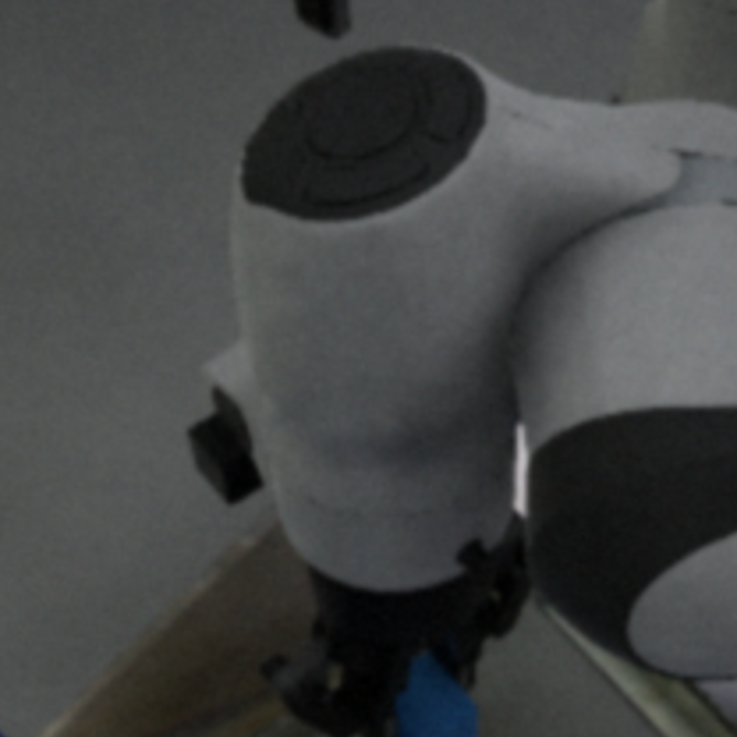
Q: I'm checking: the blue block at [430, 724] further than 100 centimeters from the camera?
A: no
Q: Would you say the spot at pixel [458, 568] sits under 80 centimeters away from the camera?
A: yes
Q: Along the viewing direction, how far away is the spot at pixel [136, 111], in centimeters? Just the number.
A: 228.0
